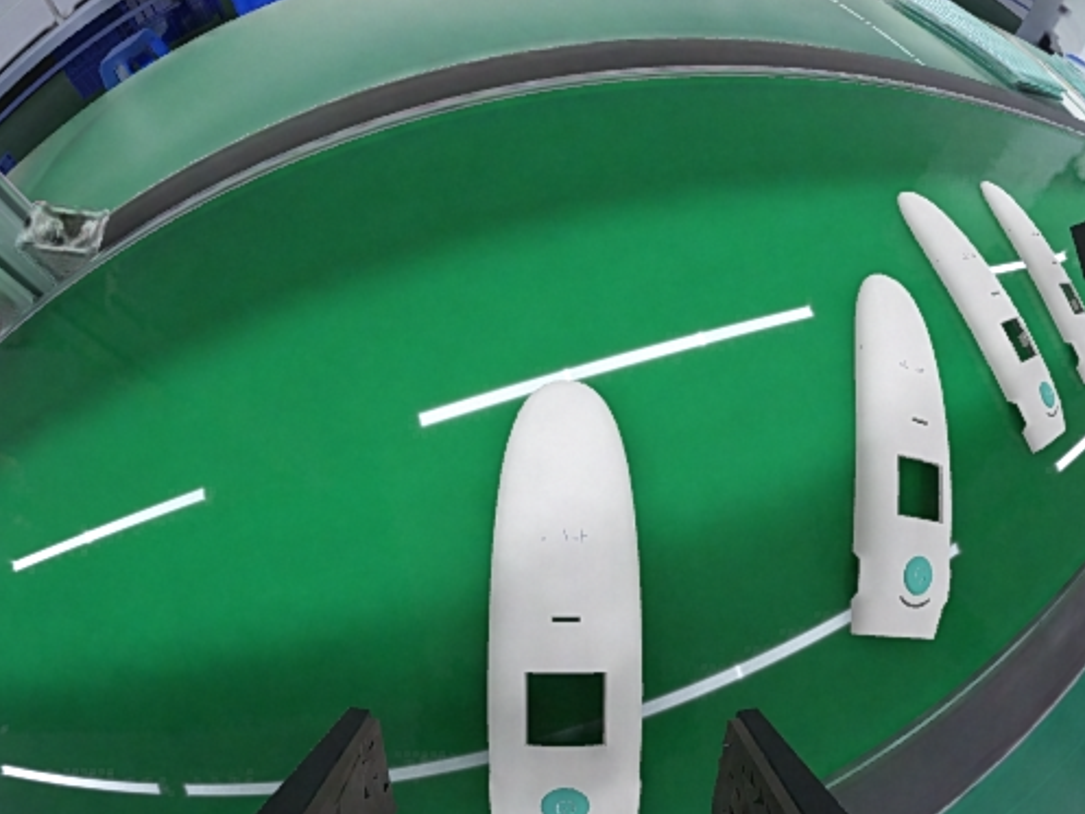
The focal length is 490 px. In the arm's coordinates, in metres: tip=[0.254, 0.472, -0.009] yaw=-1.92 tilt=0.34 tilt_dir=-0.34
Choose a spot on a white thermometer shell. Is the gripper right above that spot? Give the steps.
White thermometer shell: at (555, 431)
Going straight down, the gripper lands at: (554, 725)
Offset right in the image ≈ 0.001 m
Offset up in the image ≈ 0.079 m
Image right, in the arm's axes = (cos(yaw), sin(yaw)) = (cos(-1.92), sin(-1.92)) = (-0.342, -0.940)
Image up, in the arm's axes = (-sin(yaw), cos(yaw)) = (0.940, -0.342)
Move = offset right × image right + offset up × image up = 0.001 × (-0.342, -0.940) + 0.079 × (0.940, -0.342) = (0.074, -0.028) m
Goal = tip + move = (0.254, 0.472) + (0.074, -0.028) = (0.328, 0.444) m
Distance to move = √(0.074² + (-0.028)²) = 0.079 m
Lined up (within 0.02 m)? 0.079 ≥ 0.02, so no
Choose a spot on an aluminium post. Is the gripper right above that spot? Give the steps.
Aluminium post: at (20, 295)
Going straight down, the gripper lands at: (554, 725)
Offset right in the image ≈ -0.311 m
Offset up in the image ≈ 0.165 m
Image right, in the arm's axes = (cos(yaw), sin(yaw)) = (cos(-1.92), sin(-1.92)) = (-0.342, -0.940)
Image up, in the arm's axes = (-sin(yaw), cos(yaw)) = (0.940, -0.342)
Move = offset right × image right + offset up × image up = -0.311 × (-0.342, -0.940) + 0.165 × (0.940, -0.342) = (0.261, 0.236) m
Goal = tip + move = (0.254, 0.472) + (0.261, 0.236) = (0.515, 0.708) m
Distance to move = √(0.261² + 0.236²) = 0.352 m
Lined up (within 0.02 m)? 0.352 ≥ 0.02, so no
